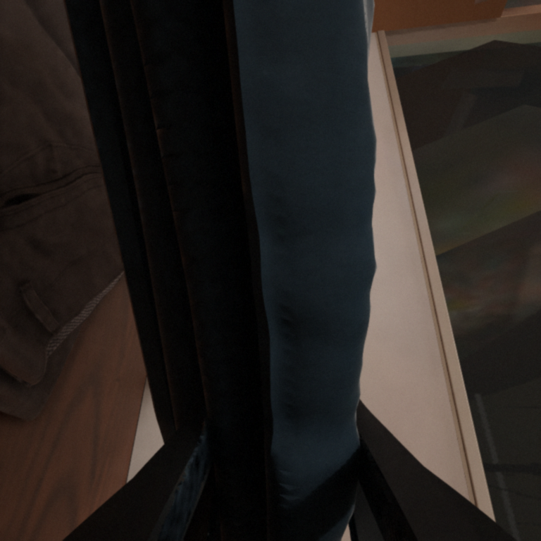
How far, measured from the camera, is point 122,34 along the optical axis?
6.1 cm

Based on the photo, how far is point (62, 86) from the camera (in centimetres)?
27.7

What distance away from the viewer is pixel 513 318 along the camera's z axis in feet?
1.476

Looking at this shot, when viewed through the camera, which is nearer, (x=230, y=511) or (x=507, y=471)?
(x=230, y=511)

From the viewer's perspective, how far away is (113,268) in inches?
13.05

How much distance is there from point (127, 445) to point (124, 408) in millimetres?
45

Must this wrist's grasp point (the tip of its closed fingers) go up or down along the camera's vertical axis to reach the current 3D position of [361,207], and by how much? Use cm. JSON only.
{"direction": "up", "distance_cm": 4.6}

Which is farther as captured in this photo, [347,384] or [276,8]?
[347,384]

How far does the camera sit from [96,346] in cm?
34.5

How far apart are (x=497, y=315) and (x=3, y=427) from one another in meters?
0.532

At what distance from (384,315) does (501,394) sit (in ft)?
0.526

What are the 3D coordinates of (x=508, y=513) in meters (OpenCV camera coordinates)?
(0.248, 0.254, 0.360)

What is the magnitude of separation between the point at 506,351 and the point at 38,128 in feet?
1.765

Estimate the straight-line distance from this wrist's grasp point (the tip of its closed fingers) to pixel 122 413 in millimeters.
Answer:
358

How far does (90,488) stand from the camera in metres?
0.329

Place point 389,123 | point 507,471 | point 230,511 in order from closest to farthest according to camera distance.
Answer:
1. point 230,511
2. point 507,471
3. point 389,123

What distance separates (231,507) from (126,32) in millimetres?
99

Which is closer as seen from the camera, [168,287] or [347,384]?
[347,384]

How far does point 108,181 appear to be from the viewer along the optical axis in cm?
9.2

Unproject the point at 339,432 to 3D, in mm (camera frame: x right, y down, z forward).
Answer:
(12, 29, 62)

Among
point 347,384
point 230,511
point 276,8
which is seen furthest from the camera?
point 230,511

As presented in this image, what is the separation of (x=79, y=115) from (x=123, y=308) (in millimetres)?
204

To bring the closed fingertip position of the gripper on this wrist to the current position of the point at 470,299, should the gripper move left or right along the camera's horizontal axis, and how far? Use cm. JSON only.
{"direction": "right", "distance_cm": 27.0}

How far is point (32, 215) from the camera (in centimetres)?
23.2

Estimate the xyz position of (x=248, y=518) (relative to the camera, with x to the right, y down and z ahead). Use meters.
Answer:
(-0.005, 0.059, 0.082)

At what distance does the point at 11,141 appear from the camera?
8.84 inches

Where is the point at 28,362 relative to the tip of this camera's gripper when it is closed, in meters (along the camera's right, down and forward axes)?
(-0.155, 0.020, 0.124)
